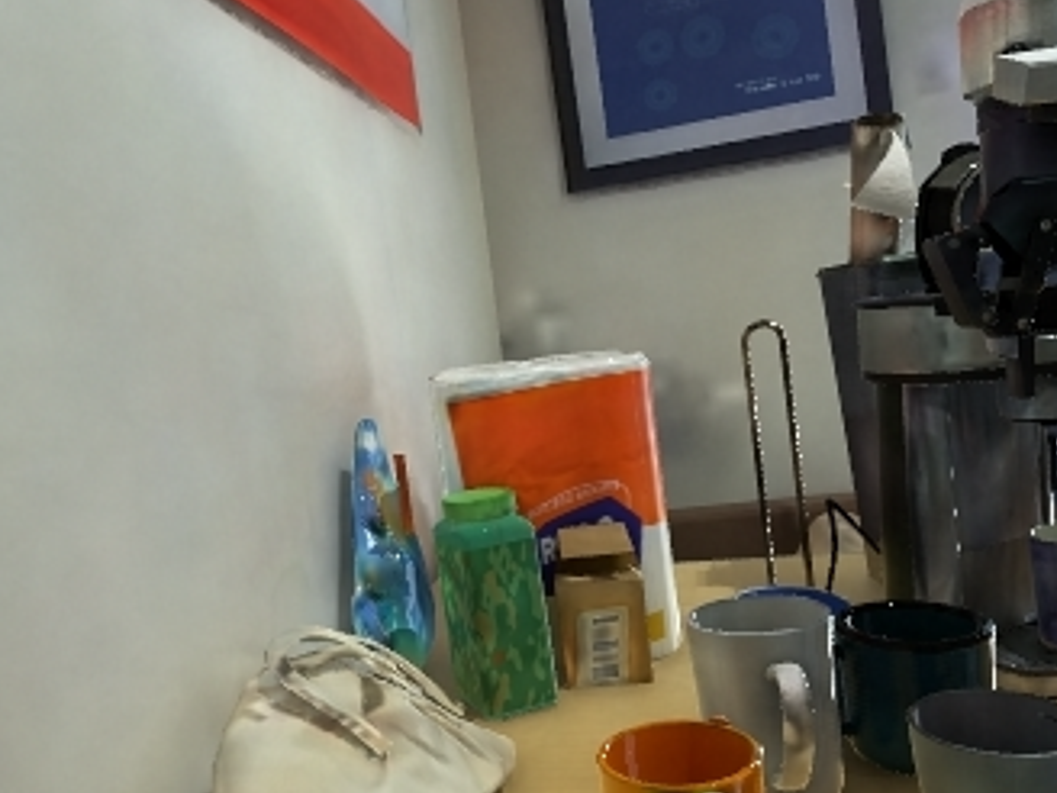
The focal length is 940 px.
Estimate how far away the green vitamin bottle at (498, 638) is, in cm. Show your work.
Physical span ~ 17.0 cm
Edges: (482, 522), (510, 715)
Span in the image = sqrt((510 - 482)**2 + (715 - 522)**2) = 195 px
Distance from the camera = focal length * physical span / span in the image = 940 * 17.0 / 195 = 81.9 cm
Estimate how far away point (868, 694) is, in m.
0.645
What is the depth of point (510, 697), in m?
0.818
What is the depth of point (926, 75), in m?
1.806
